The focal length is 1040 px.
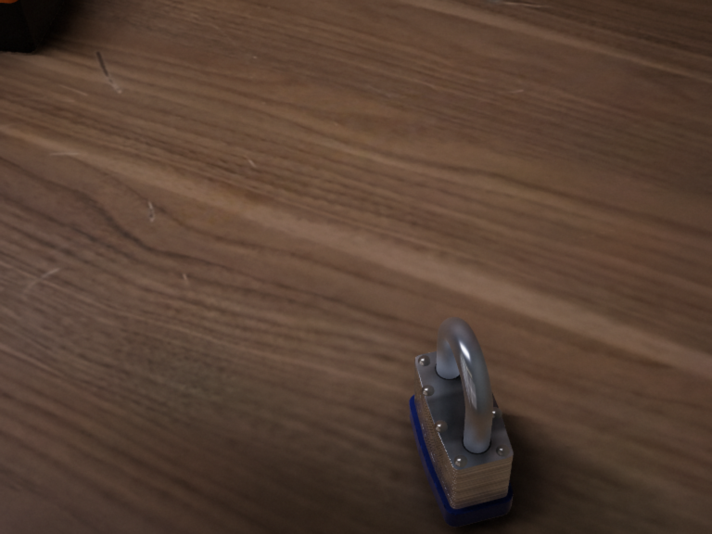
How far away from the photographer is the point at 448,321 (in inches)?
13.37

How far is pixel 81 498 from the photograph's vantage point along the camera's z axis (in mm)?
384

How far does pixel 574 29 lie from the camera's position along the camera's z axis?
21.61 inches

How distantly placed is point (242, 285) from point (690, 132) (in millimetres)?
224

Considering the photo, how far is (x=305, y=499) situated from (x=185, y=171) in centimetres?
18.2

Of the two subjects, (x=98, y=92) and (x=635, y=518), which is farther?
(x=98, y=92)

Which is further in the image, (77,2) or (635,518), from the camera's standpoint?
(77,2)

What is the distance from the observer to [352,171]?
487 mm

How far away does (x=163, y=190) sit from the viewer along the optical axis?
0.484m

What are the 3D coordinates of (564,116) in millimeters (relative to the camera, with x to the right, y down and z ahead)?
(101, -73, 506)

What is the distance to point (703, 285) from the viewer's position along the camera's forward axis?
43.6cm

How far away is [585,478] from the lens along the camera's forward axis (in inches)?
14.98

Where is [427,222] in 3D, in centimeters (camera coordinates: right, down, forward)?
(3.2, -2.0, 46.5)

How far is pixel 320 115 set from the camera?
513 mm

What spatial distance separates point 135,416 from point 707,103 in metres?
0.308

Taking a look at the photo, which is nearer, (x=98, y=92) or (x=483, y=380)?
(x=483, y=380)

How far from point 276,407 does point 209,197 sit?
12.0cm

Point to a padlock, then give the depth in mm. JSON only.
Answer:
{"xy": [477, 464], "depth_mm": 342}
